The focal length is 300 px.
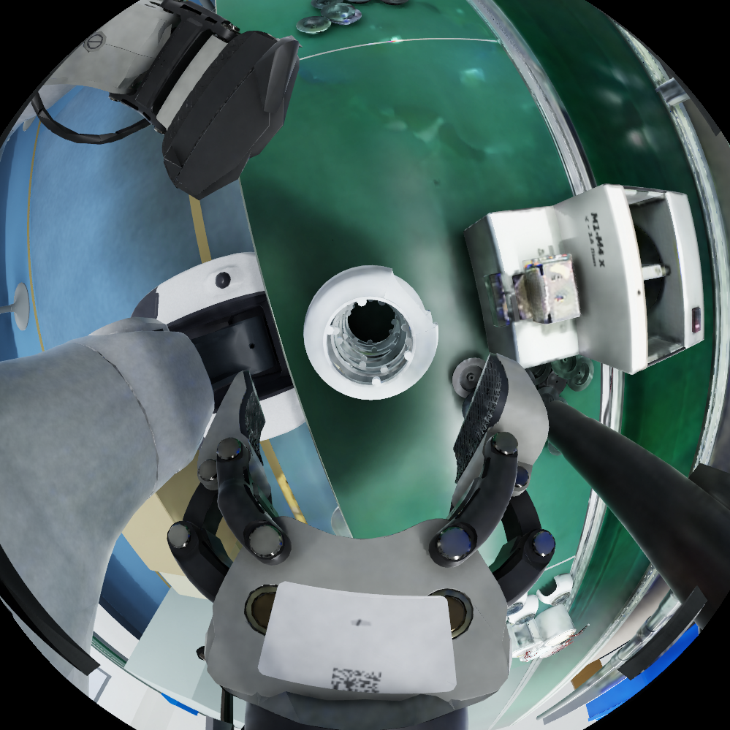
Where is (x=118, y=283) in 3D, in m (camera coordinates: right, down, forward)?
(-1.258, -0.422, 1.101)

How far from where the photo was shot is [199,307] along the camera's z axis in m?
0.760

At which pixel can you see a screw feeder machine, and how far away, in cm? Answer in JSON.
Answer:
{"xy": [610, 290], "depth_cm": 14.2}

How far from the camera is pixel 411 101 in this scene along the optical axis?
0.713 feet

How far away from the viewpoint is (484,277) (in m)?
0.207

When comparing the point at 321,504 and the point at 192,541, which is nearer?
the point at 192,541

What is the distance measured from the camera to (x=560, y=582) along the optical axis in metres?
0.349

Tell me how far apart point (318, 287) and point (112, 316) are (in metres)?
1.563

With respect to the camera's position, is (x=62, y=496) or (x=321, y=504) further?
(x=321, y=504)

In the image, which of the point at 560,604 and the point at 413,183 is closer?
the point at 413,183

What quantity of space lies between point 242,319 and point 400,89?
943 mm

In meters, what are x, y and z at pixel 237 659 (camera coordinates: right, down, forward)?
(-0.028, 0.064, 0.037)

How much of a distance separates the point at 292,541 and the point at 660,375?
1.642 feet

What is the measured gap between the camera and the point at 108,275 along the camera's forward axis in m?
1.091

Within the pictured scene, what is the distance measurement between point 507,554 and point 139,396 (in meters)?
0.334

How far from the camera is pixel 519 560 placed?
0.061 m

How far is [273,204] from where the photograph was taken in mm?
249

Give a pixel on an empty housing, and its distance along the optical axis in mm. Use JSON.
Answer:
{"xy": [378, 282], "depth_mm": 136}

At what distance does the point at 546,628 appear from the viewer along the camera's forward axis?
35.8 cm
